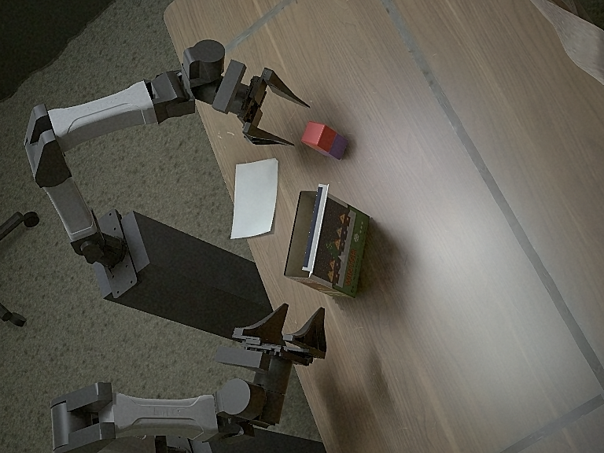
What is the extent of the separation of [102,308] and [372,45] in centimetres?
176.2

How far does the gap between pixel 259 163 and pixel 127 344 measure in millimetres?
1446

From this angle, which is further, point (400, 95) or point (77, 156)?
point (77, 156)

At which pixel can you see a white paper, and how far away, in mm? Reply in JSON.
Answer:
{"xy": [256, 208], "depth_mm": 2058}

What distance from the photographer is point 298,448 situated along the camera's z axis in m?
2.23

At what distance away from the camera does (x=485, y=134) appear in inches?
71.54

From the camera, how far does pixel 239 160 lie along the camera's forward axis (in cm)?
212.1

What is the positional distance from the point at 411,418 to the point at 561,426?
25.8cm

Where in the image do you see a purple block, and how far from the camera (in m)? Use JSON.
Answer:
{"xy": [337, 147], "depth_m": 1.958}

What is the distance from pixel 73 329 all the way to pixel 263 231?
1674mm

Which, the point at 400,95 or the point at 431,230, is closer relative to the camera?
the point at 431,230

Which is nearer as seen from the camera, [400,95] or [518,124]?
[518,124]

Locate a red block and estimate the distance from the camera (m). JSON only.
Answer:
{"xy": [316, 131], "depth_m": 1.921}

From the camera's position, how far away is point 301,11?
2.14 meters

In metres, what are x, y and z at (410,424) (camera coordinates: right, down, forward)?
(0.179, 0.327, 1.742)

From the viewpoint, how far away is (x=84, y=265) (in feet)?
11.71

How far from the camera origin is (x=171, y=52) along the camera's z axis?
3.62 meters

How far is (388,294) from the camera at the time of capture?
1.84m

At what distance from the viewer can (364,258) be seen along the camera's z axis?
74.22 inches

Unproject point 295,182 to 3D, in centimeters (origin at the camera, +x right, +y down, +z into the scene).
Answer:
(-1.3, -8.5, 202.4)
